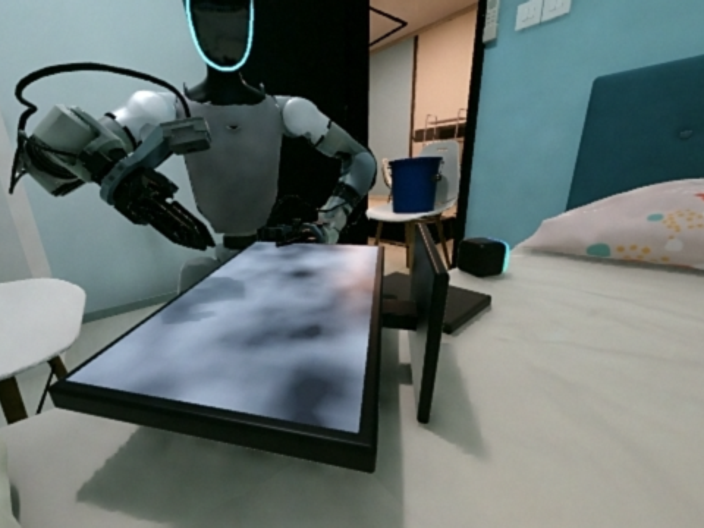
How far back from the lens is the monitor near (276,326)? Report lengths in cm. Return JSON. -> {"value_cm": 29.3}
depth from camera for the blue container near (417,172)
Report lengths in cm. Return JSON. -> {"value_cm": 169.2}
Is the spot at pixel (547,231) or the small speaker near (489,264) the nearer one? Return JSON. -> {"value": "small speaker near (489,264)"}
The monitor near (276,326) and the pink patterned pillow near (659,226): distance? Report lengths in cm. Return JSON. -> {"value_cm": 84.9}
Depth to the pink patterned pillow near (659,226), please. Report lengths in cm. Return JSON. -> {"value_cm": 74.4}
